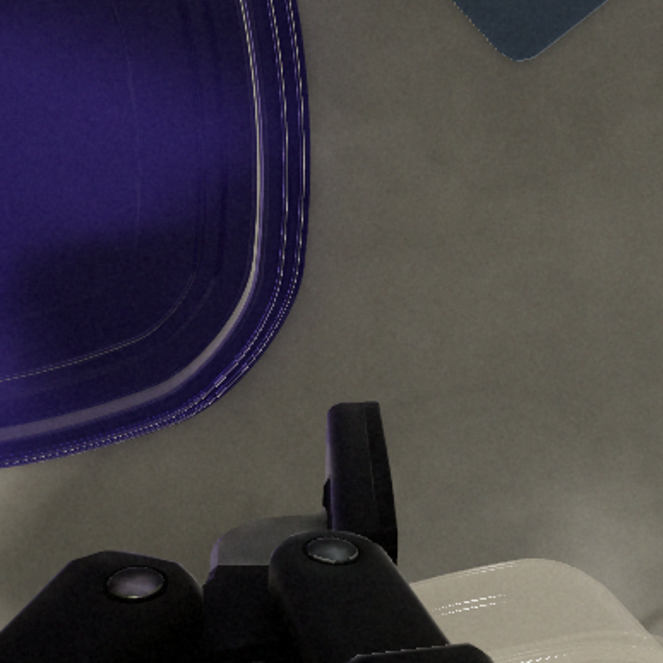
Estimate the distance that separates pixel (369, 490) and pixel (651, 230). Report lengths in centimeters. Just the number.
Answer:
16.8
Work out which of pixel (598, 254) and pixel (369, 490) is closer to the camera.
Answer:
pixel (369, 490)
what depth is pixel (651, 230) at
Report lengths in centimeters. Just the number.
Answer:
29.0
